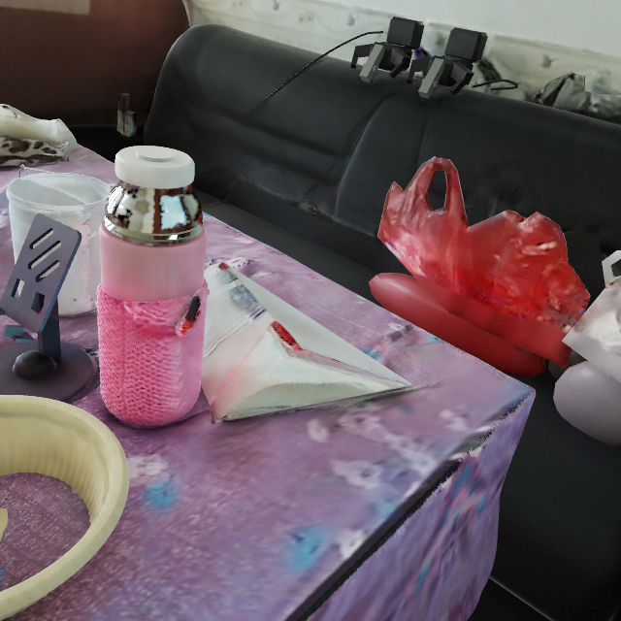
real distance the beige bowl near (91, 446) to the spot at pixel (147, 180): 0.16 m
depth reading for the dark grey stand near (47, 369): 0.45 m
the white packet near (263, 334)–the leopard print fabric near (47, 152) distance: 0.58 m
